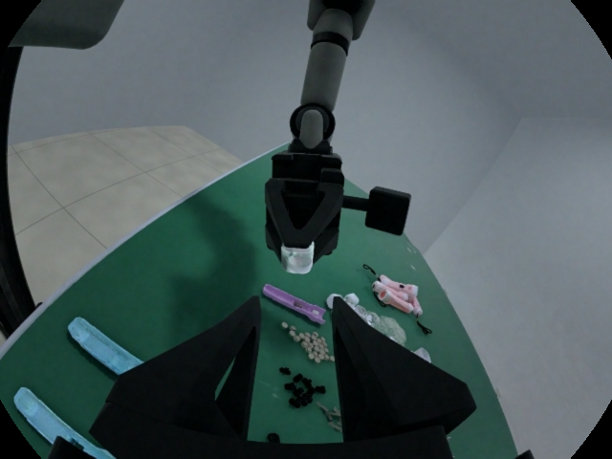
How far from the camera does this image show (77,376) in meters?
0.092

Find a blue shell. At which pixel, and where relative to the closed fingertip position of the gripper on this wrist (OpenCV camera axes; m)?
(124, 360), offset (-0.131, 0.062, 0.016)

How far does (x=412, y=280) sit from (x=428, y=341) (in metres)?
0.258

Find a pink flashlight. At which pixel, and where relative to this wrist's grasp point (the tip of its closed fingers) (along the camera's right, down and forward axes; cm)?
(411, 288), offset (23.4, 9.1, 36.9)

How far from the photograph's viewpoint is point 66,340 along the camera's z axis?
0.103 meters

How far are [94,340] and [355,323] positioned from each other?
192mm

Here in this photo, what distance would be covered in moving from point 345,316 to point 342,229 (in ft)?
1.867

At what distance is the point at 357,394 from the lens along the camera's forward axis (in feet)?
0.255

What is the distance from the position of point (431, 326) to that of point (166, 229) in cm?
55.6

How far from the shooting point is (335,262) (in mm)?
465

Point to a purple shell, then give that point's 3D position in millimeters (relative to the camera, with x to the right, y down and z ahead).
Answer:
(274,293), at (-39, 80, 296)

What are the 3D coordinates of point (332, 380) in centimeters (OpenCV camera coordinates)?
(2.9, 16.6, 23.0)

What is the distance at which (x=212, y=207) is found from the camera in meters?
0.372

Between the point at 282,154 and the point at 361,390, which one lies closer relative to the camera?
the point at 361,390

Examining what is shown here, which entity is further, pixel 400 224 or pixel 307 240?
pixel 400 224

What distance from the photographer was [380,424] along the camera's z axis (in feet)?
0.128

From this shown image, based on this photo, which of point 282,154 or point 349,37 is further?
point 349,37

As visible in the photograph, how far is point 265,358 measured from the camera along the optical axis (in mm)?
212

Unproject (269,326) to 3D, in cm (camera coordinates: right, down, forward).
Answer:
(-4.1, 10.7, 24.9)

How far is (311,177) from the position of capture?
225mm
